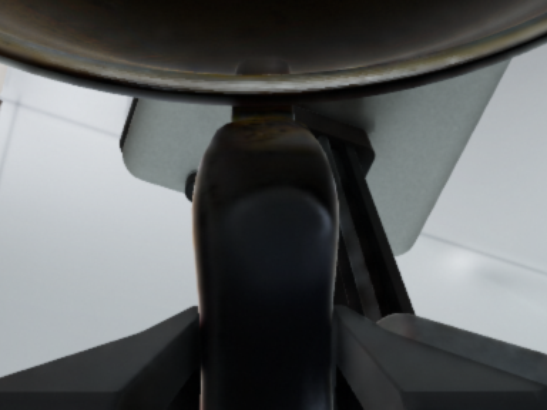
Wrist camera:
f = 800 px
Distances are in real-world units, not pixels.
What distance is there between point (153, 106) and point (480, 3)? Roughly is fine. Roughly 89 centimetres
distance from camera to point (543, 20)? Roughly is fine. Roughly 19 centimetres
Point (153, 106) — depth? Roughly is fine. Roughly 111 centimetres
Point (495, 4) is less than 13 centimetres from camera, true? Nope
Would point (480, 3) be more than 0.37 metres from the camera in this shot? Nope
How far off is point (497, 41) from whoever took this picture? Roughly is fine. Roughly 19 centimetres
